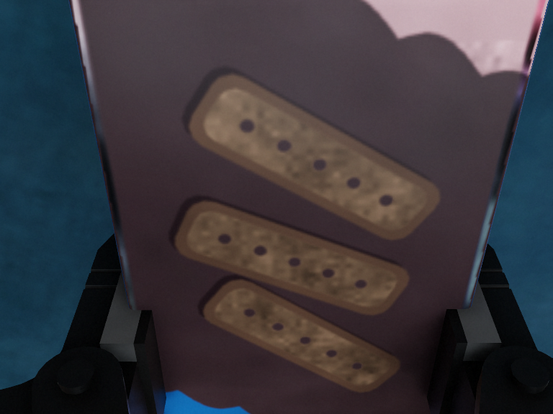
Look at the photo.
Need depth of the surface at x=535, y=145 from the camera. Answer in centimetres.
23.0 centimeters.

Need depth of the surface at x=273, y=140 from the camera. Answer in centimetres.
8.1 centimeters.

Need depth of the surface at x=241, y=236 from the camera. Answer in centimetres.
9.1 centimeters.

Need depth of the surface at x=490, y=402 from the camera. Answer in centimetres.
8.5 centimeters.

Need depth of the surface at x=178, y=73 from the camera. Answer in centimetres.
7.6 centimeters.

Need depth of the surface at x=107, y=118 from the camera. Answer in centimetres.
7.9 centimeters.

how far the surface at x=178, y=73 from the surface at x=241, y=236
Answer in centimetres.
2.6 centimeters.

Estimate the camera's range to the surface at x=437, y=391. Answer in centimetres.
10.6 centimeters.

